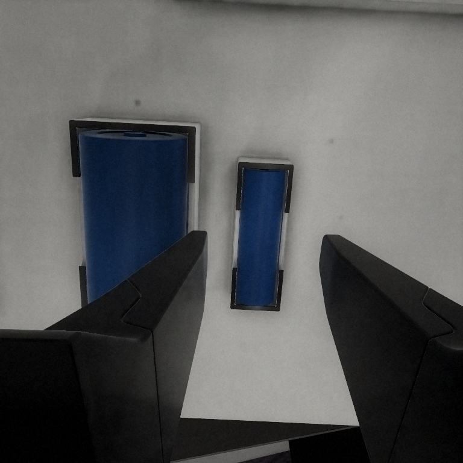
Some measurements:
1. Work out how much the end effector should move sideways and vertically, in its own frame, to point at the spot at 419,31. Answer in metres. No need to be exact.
To center the spot at 419,31 on the tool axis, the gripper moves 0.05 metres to the right and 0.05 metres up.
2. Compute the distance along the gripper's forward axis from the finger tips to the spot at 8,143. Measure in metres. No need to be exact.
The approach depth from the fingertips to the spot at 8,143 is about 0.05 metres.
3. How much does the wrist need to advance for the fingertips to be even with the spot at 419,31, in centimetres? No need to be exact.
The forward distance from the fingertips along the gripper's axis to the spot at 419,31 is 6 centimetres.
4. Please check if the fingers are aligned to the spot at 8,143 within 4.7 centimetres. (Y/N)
N
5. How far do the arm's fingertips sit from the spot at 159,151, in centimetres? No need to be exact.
Distance from the claw tips to the spot at 159,151 is estimated at 4 centimetres.
